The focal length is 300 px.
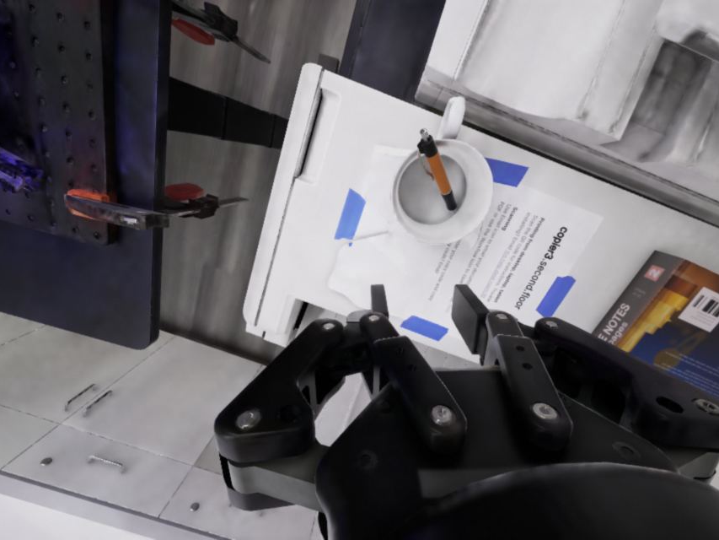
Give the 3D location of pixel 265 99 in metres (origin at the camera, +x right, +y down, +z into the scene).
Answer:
(-0.383, -0.704, 1.266)

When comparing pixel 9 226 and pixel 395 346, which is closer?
pixel 395 346

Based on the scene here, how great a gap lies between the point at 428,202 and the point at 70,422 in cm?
140.2

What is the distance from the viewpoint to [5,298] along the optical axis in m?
0.421

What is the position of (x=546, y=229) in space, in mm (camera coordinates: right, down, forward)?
(228, -49, 351)

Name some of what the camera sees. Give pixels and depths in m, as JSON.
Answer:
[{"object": "pen", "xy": [443, 185], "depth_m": 0.288}, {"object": "drawer", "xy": [77, 466], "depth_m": 0.966}, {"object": "cabinet door", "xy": [184, 402], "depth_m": 1.260}]

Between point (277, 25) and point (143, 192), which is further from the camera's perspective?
point (277, 25)

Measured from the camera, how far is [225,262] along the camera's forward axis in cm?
152.1

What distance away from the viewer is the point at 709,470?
0.075 metres

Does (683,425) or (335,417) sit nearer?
(683,425)

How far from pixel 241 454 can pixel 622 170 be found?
1.428ft

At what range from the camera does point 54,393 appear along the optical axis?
1142 mm

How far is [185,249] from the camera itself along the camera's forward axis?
152.2 cm

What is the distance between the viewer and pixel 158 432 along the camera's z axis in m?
1.126

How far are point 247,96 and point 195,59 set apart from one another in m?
0.238

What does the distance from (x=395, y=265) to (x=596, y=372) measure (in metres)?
0.291

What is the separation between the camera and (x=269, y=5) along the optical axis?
3.811 feet

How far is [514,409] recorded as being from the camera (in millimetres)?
76
